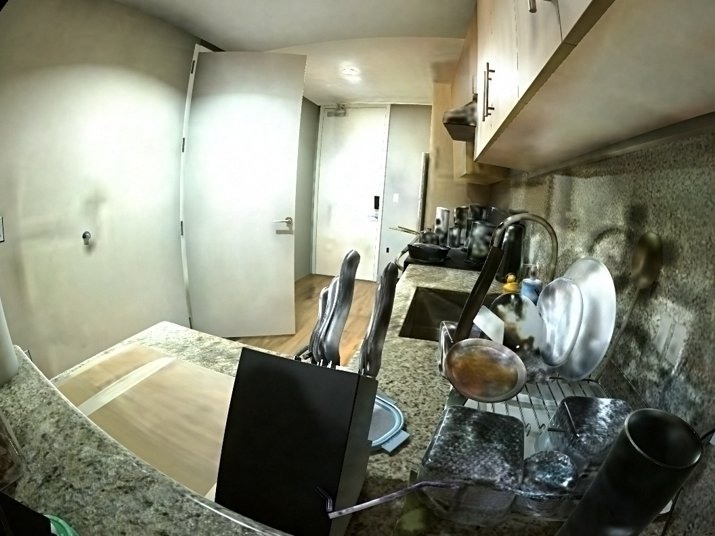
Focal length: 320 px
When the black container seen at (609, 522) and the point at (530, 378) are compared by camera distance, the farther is the point at (530, 378).
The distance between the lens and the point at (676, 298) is 33.7 centimetres.
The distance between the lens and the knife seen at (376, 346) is 31.2 centimetres.
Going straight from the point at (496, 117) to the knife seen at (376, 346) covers 76.1 centimetres.
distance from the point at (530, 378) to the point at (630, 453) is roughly 48.2 centimetres
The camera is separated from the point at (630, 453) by 14.9 centimetres.
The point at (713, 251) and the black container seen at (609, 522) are 40.7 centimetres apart.
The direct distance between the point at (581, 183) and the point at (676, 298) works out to 57.7 centimetres.
